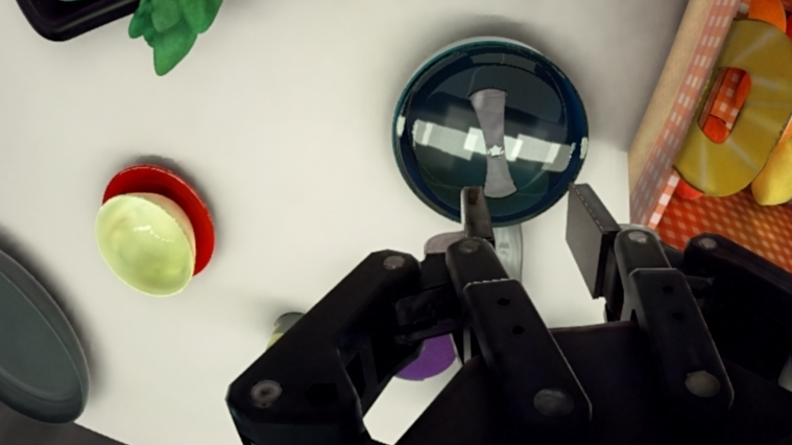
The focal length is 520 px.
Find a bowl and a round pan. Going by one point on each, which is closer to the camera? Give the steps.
Bowl: pixel (140, 253), depth ≈ 35.0 cm
Round pan: pixel (530, 161), depth ≈ 29.0 cm
Comparison: 29.0 < 35.0
Closer to the camera: round pan
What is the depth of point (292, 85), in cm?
31.0
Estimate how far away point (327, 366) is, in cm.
8.7
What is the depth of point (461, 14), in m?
0.289
